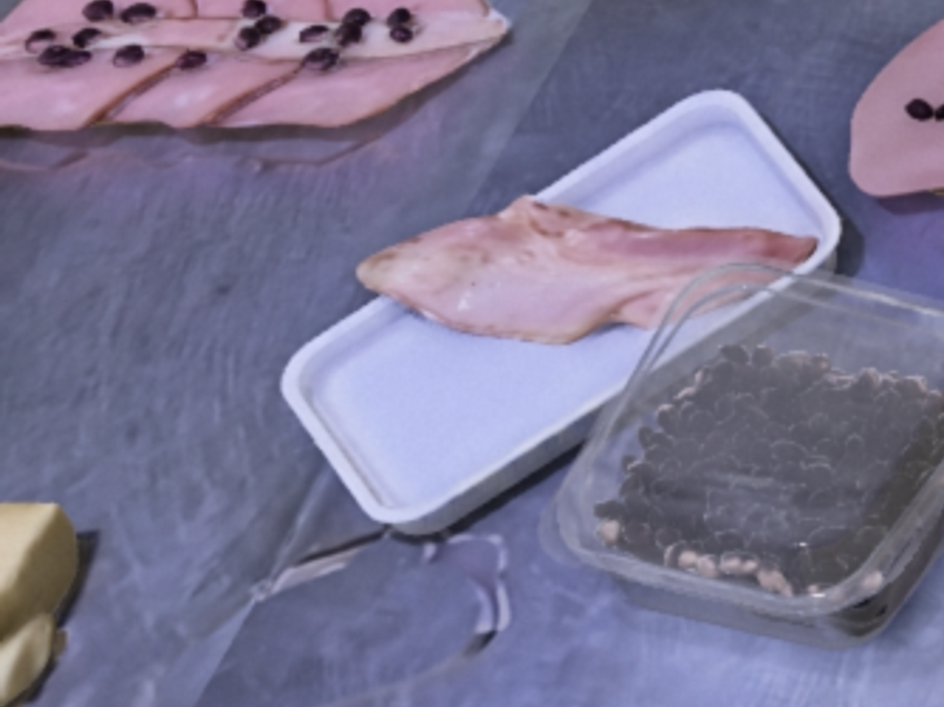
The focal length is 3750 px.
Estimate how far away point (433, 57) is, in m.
1.606
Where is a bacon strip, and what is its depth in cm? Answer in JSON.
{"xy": [479, 26], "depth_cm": 160.8}
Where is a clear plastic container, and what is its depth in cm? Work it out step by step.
Pixel: (682, 485)
Endpoints: (735, 630), (827, 271)
Apparent span = √((827 - 735)² + (630 - 271)²) = 371 px
Physical span ≈ 13.5 cm
Depth = focal length × physical span / apparent span = 3750 × 13.5 / 371 = 136.5 cm
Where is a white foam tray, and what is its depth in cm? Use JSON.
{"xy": [464, 436], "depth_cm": 145.6}
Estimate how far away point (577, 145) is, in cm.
155.3
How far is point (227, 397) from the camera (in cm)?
151.9
